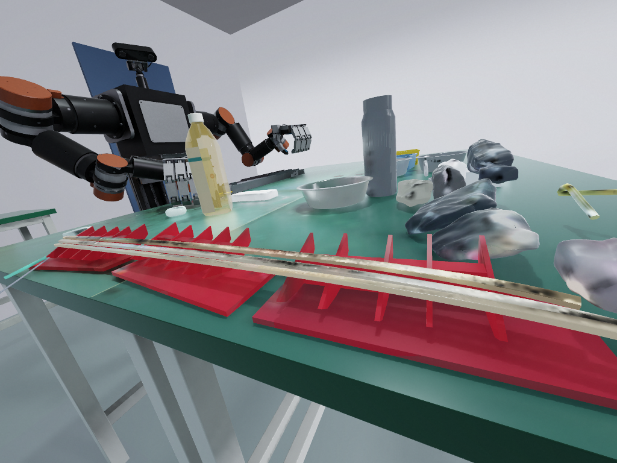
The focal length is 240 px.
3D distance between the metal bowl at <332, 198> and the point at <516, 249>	32.3 centimeters
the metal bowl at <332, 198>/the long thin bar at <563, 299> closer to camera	the long thin bar
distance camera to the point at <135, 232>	37.7 centimeters
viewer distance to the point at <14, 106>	73.7 centimeters
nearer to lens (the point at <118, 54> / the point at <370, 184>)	the point at <370, 184>
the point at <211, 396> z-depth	33.1 centimeters
